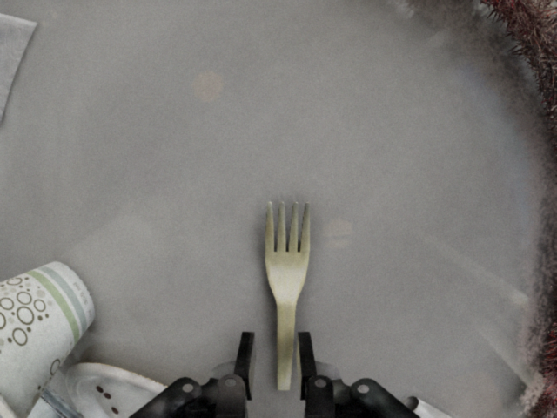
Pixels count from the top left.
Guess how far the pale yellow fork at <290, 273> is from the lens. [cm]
14.1

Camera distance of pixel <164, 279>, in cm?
14.9

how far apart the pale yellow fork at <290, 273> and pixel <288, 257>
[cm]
1.0

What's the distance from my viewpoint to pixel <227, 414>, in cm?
7.6

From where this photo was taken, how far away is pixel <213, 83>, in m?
0.124

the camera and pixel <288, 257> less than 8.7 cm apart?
no

